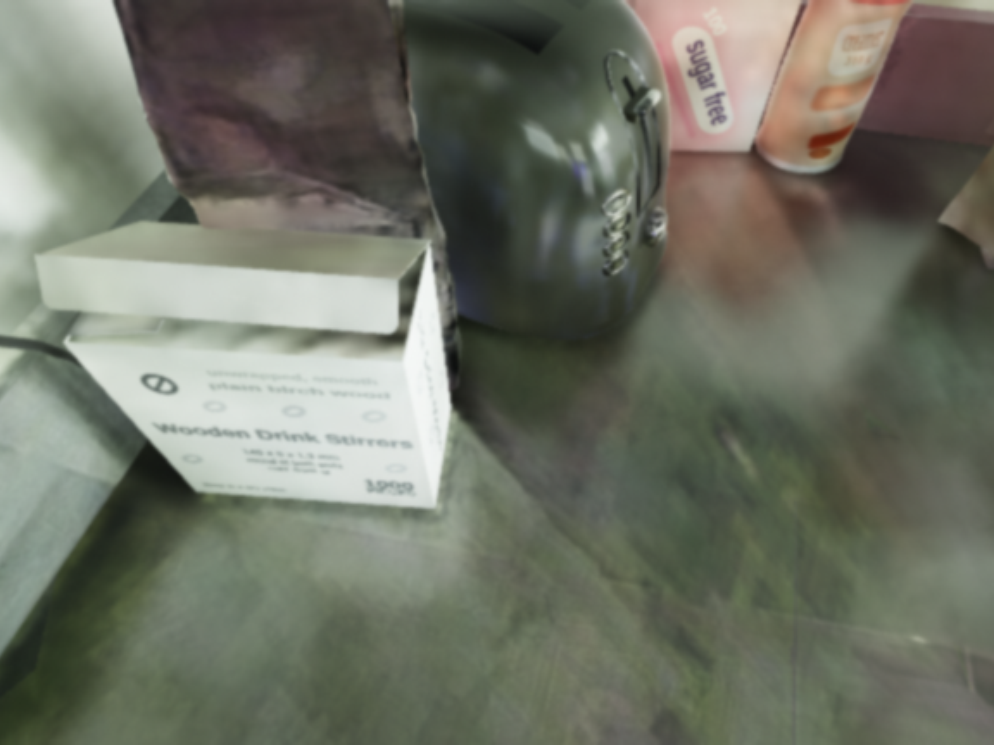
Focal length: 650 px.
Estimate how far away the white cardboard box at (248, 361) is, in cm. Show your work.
Physical span ≈ 16.9 cm
Edge pixels: (69, 349), (446, 375)
Apparent span = √((446 − 69)² + (375 − 349)²) = 378 px
Depth = focal length × physical span / apparent span = 650 × 16.9 / 378 = 29.1 cm
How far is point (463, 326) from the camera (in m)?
0.456
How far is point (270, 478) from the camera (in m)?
0.360
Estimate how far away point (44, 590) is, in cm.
35.0
